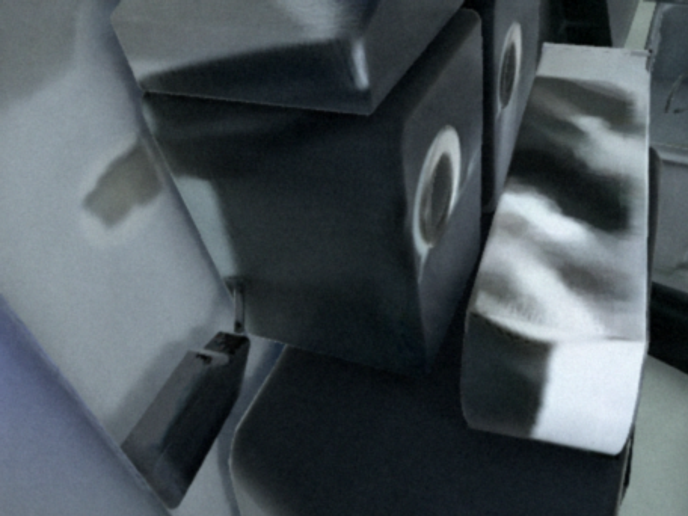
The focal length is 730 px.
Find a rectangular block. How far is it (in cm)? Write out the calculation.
Position in the image: (562, 382)
Edge pixels: (487, 240), (646, 256)
Apparent size = sqrt((646 - 487)^2 + (256 - 240)^2) = 160 px
True size ≈ 3.9 cm
Distance = focal length * true size / apparent size = 730 * 3.9 / 160 = 17.8 cm
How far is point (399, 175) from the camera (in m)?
0.154
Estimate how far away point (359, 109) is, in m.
0.142
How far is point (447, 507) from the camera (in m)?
0.186
